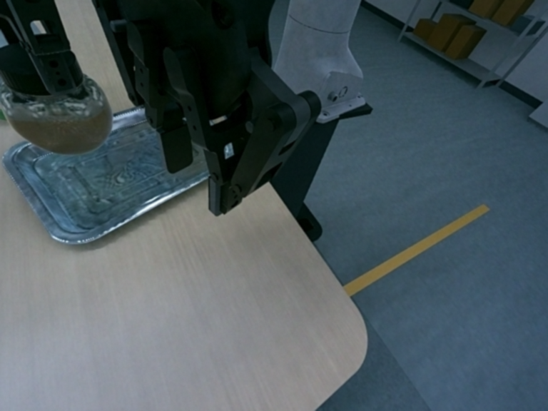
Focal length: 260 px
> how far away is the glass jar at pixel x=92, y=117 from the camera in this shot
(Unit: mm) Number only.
267
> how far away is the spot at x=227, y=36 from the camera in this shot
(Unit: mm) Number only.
88
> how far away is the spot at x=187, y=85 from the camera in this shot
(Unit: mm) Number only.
104
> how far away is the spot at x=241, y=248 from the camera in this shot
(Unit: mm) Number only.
310
